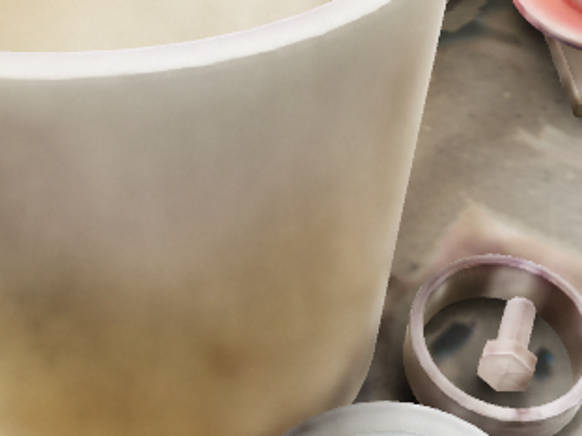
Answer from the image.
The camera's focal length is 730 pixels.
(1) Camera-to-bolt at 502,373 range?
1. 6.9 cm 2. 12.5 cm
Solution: 2. 12.5 cm
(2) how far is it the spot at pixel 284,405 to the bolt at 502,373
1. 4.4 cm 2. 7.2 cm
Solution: 1. 4.4 cm
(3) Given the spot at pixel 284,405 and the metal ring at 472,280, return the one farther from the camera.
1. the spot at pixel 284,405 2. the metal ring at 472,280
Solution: 2. the metal ring at 472,280
